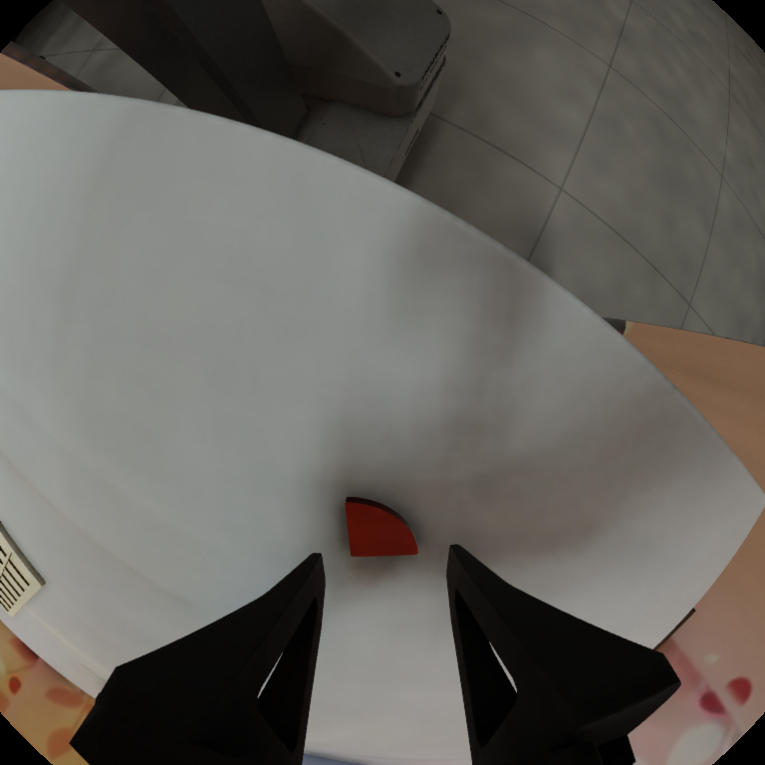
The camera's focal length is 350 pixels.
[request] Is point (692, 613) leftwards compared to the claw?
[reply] No
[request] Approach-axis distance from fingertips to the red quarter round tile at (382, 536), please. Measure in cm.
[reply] 1.4
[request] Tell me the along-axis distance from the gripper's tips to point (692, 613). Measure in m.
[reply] 0.024
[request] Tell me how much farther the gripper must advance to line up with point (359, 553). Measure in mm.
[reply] 14
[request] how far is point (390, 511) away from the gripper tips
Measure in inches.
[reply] 0.8
